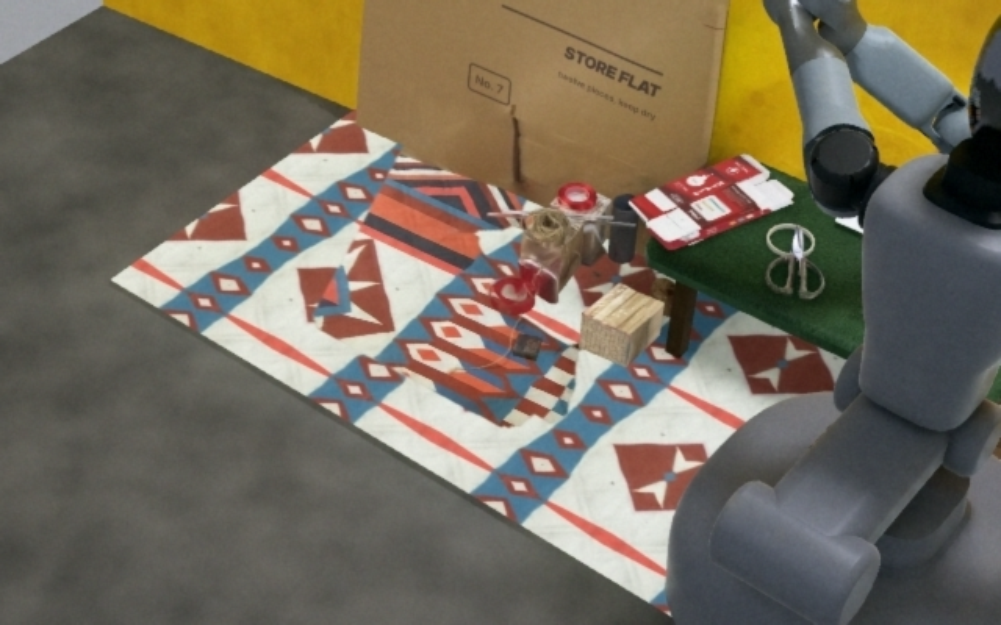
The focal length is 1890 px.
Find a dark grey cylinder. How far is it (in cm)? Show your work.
Position in the image: (617, 239)
Opposite edges: (620, 263), (627, 193)
Span in the image = √((627 − 620)² + (263 − 193)²) = 70 px
Actual span ≈ 14.6 cm
Distance from the camera = focal length × actual span ÷ span in the image = 1890 × 14.6 ÷ 70 = 394.2 cm
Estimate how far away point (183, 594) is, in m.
3.19
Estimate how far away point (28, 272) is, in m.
3.79
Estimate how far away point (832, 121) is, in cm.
279.1
